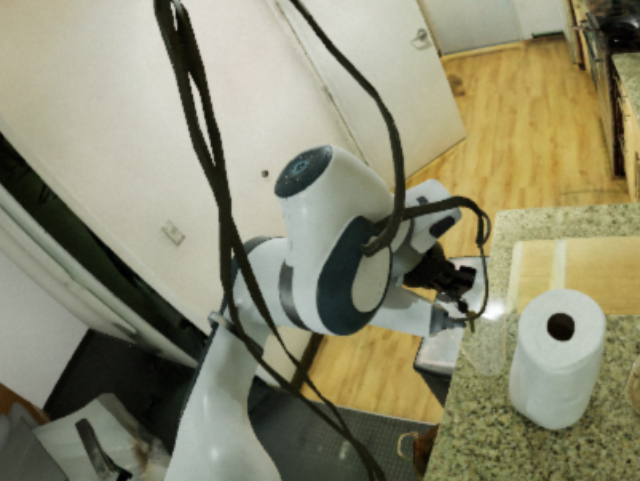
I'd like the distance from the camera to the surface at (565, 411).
It's about 555 millimetres away.

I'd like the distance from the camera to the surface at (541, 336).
It's about 512 millimetres away.

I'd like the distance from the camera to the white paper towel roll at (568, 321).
It's about 521 millimetres away.

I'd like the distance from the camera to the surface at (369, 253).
It's about 342 millimetres away.

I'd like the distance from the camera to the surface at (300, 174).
It's about 367 millimetres away.

